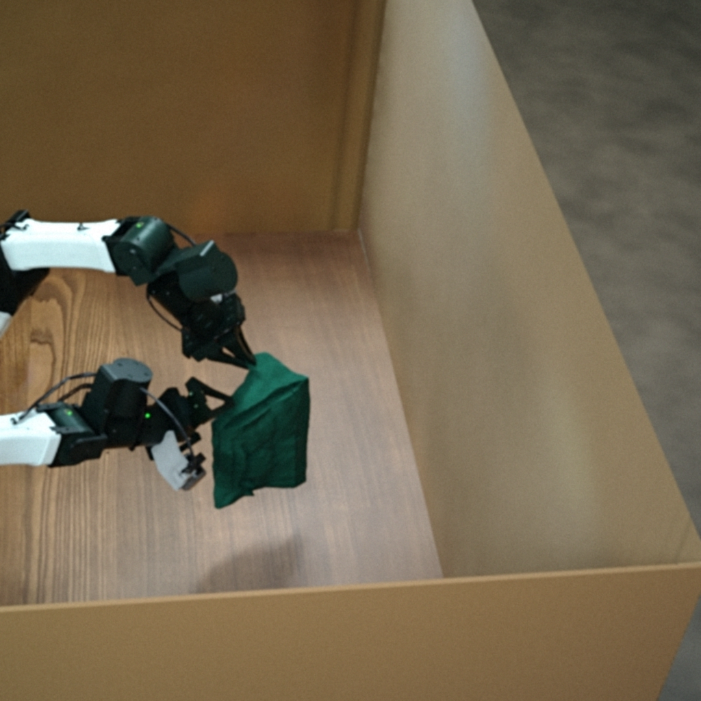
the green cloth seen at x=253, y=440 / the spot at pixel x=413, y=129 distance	0.64 m
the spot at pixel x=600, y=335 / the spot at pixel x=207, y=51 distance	1.31 m
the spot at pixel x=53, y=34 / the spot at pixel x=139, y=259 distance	0.76 m
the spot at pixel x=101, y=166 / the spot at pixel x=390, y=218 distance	0.57 m
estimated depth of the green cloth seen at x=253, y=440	2.04 m
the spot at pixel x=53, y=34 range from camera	2.47 m
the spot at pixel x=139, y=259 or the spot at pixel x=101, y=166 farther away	the spot at pixel x=101, y=166
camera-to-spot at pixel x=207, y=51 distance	2.55 m
